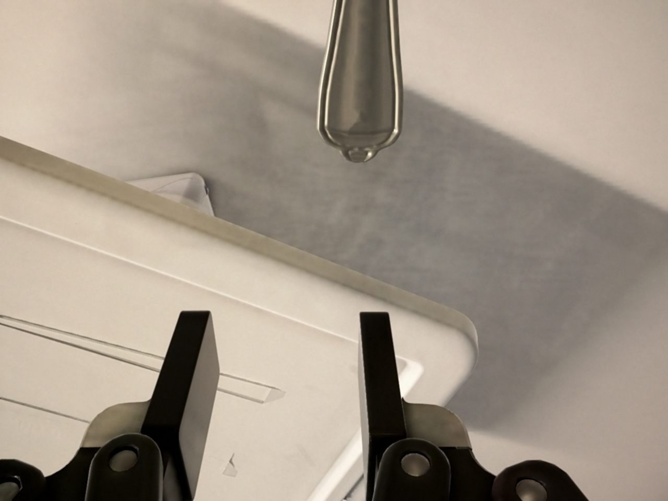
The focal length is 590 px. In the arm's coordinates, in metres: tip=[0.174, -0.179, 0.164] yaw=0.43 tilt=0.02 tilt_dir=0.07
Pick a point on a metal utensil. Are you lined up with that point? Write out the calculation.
Metal utensil: pixel (351, 121)
Going straight down, the gripper lands at: (305, 79)
Offset right in the image: about 0.017 m
Offset up in the image: about 0.034 m (as if seen from straight overhead; perspective puts the point's pixel below the landing spot)
Image right, in the arm's axes = (cos(yaw), sin(yaw)) = (cos(0.43), sin(0.43)) = (0.909, 0.417)
Image up, in the arm's axes = (-sin(yaw), cos(yaw)) = (-0.417, 0.909)
Move = offset right * image right + offset up * image up = 0.017 * (0.909, 0.417) + 0.034 * (-0.417, 0.909) = (0.001, 0.038) m
New position = tip + move = (0.174, -0.179) + (0.001, 0.038) = (0.175, -0.141) m
Distance to move = sqrt(0.001^2 + 0.038^2) = 0.038 m
Lined up (within 0.02 m)? 0.038 >= 0.02, so no
